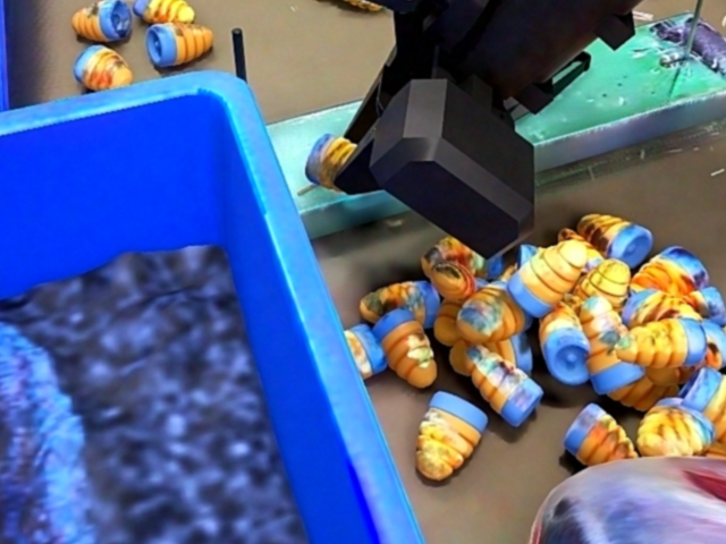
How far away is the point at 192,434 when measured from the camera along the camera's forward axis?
369 mm

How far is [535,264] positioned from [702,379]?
0.082m

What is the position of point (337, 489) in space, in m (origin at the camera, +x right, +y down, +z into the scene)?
(-0.008, 0.065, 0.280)

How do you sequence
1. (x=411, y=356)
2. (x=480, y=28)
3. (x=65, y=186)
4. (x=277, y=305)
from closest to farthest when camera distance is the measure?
(x=277, y=305) < (x=480, y=28) < (x=65, y=186) < (x=411, y=356)

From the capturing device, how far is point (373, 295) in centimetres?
43.9

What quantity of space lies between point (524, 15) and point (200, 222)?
0.170 m

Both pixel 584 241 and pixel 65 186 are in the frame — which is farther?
pixel 584 241

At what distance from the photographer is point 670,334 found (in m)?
0.377

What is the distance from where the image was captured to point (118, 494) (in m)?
0.342

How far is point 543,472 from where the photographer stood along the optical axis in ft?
1.302

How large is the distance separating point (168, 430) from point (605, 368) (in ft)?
0.589

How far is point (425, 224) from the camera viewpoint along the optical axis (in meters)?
0.489

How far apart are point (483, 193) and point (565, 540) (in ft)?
0.392

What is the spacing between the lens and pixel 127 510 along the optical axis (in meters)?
0.338

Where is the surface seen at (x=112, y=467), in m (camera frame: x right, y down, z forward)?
(-0.093, 0.073, 0.349)

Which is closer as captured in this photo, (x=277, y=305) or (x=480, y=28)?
(x=277, y=305)

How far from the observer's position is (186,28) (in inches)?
22.21
